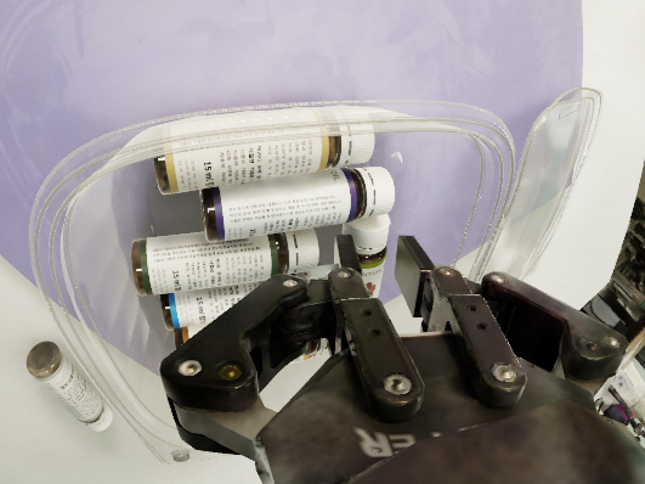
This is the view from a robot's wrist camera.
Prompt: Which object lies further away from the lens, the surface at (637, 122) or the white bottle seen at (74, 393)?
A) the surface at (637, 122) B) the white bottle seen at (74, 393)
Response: A) the surface at (637, 122)

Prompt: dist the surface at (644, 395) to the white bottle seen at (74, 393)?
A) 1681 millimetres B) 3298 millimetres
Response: A) 1681 millimetres

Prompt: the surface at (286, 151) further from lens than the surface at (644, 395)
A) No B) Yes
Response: A) No

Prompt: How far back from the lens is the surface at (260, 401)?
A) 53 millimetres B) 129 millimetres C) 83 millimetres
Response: C) 83 millimetres

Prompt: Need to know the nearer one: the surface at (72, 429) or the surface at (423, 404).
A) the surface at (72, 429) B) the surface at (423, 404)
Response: B) the surface at (423, 404)

